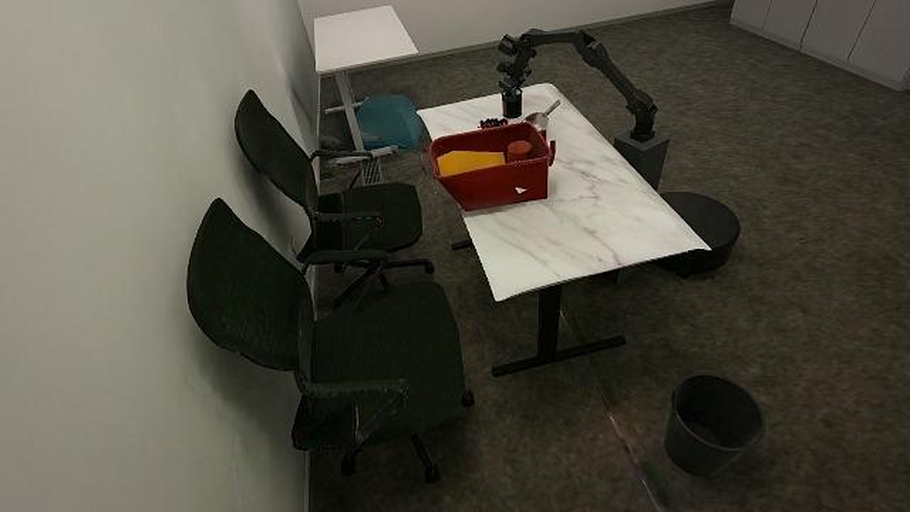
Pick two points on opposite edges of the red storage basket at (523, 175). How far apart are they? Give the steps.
True size: about 39.2 cm
Edge pixels: (433, 176), (554, 157)
Apparent size = sqrt((554 - 433)^2 + (176 - 157)^2) = 122 px
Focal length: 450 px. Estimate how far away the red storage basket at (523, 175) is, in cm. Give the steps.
Depth = focal length * true size / apparent size = 450 * 39.2 / 122 = 144.6 cm
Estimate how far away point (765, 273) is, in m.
2.074
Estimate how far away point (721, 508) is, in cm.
140.1
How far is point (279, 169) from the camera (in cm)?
169.1
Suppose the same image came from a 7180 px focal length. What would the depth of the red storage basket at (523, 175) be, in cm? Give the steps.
Depth = focal length * true size / apparent size = 7180 * 39.2 / 122 = 2307.0 cm
